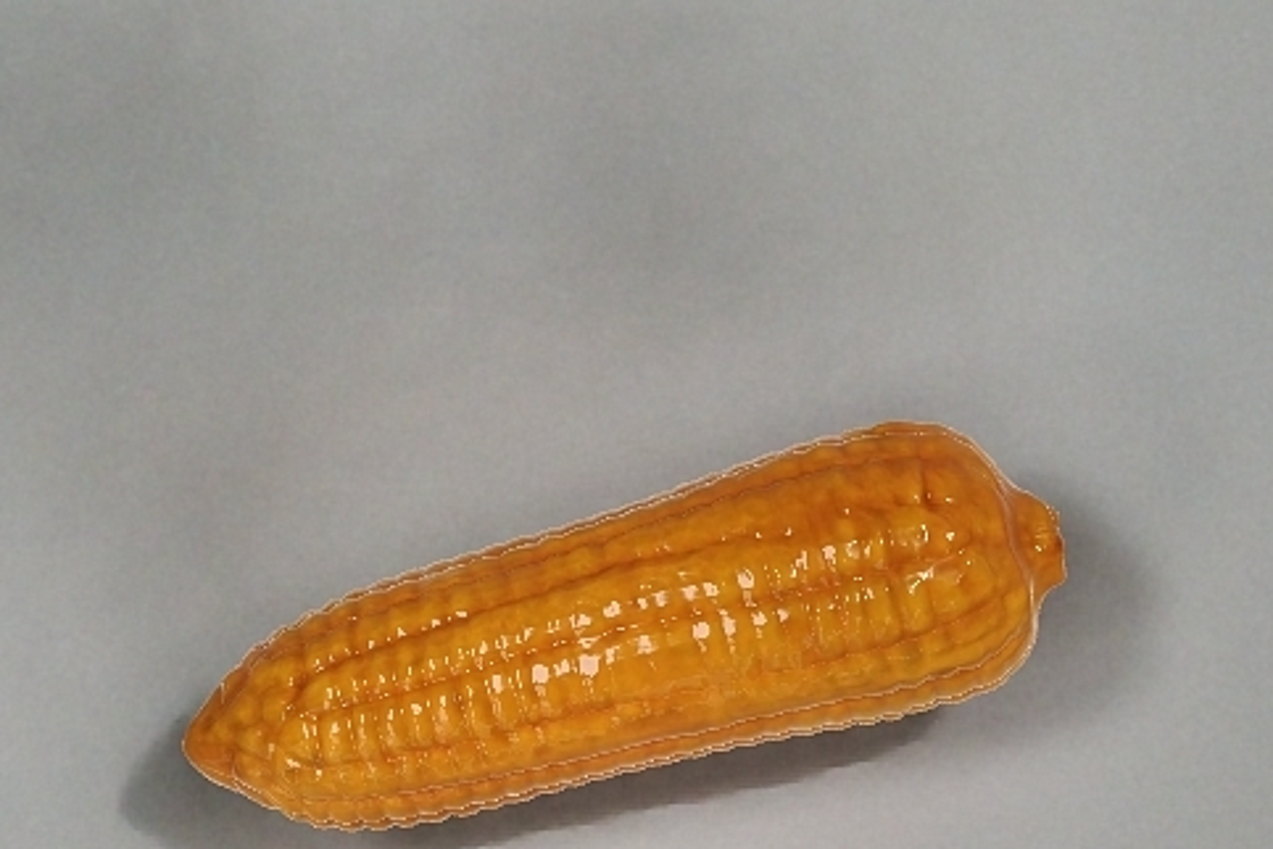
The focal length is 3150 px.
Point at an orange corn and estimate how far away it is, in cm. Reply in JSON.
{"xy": [662, 668], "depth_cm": 45.6}
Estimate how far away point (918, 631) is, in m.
0.453
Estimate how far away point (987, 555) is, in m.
0.454
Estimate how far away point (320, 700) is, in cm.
47.0
